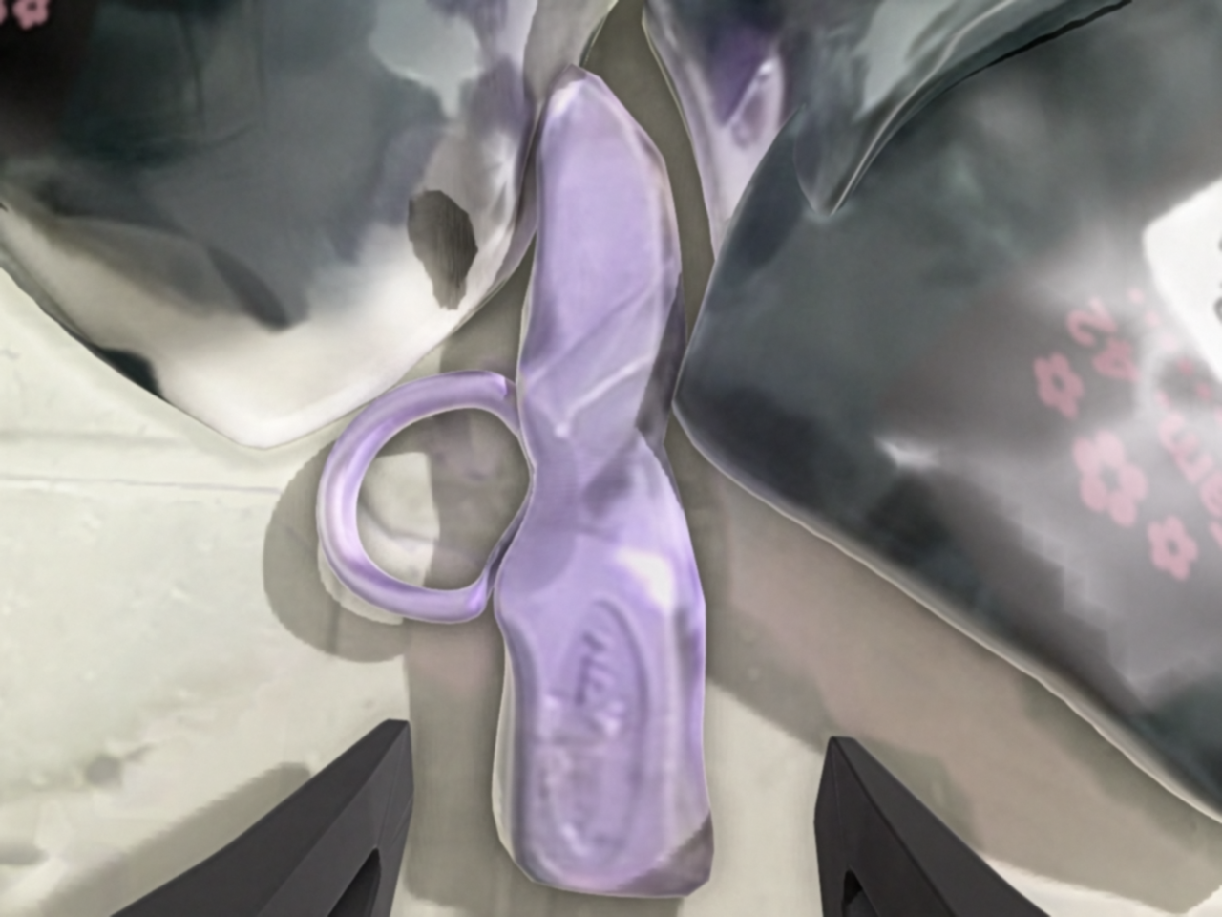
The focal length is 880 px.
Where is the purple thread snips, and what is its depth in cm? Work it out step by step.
Pixel: (584, 620)
Opposite edges: (317, 500), (674, 477)
Apparent size = sqrt((674 - 317)^2 + (500 - 477)^2) = 358 px
Actual size: about 4.9 cm
Depth = focal length * actual size / apparent size = 880 * 4.9 / 358 = 12.0 cm
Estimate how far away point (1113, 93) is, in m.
0.120
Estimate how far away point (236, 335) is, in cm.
14.0
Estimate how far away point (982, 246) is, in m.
0.112
